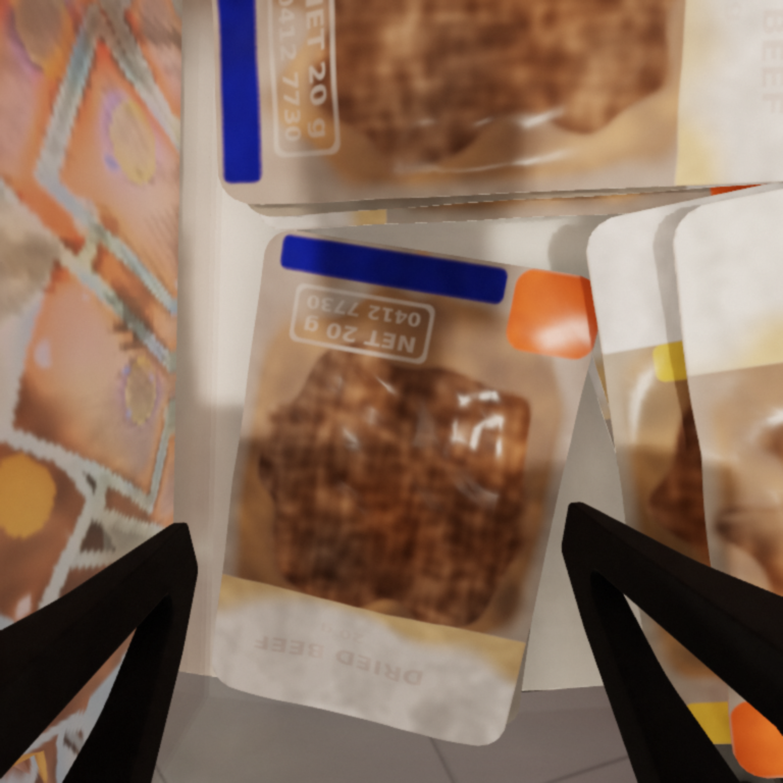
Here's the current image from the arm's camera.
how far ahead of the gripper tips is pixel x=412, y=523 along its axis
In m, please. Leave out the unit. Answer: 0.01
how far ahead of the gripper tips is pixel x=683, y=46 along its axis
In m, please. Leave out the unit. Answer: 0.02
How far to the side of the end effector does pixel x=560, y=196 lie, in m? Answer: right: 0.04
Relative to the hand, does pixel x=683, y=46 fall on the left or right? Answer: right
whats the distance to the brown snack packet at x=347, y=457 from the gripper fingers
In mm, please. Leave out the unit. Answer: 21
